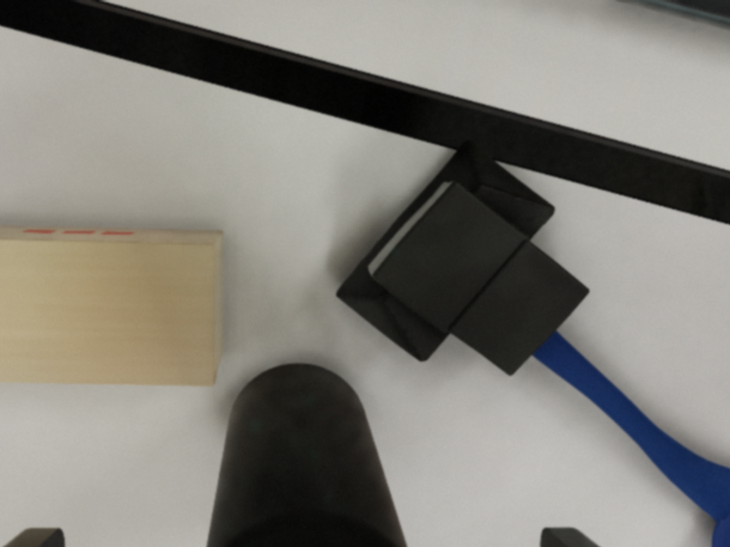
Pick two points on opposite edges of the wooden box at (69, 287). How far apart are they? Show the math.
Real span ~ 7.8 cm
Edges: (68, 384), (71, 226)
Apparent span = sqrt((71 - 68)**2 + (384 - 226)**2) = 158 px
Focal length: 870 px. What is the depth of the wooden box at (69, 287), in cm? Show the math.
Distance = focal length * real span / apparent span = 870 * 7.8 / 158 = 42.9 cm
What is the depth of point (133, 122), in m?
0.436
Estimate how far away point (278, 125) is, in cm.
43.7
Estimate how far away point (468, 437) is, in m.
0.476
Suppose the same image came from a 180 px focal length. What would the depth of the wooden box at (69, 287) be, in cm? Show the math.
Distance = focal length * real span / apparent span = 180 * 7.8 / 158 = 8.9 cm
